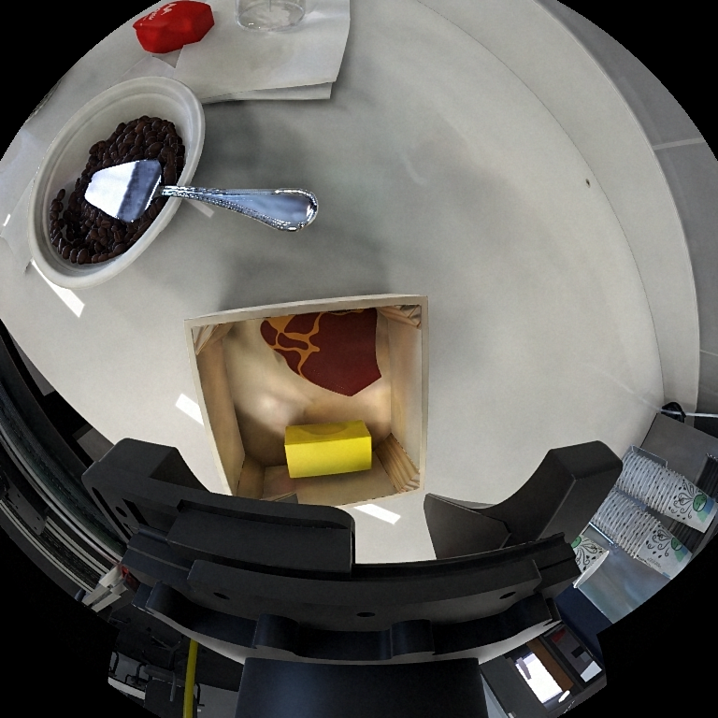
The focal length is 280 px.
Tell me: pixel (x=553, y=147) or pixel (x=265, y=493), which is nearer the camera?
It looks like pixel (x=265, y=493) is nearer.
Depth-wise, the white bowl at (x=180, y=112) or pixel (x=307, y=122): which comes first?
Going with the white bowl at (x=180, y=112).
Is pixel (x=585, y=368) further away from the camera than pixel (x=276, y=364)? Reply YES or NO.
YES
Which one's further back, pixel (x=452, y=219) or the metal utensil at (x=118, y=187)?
Pixel (x=452, y=219), I'd say.
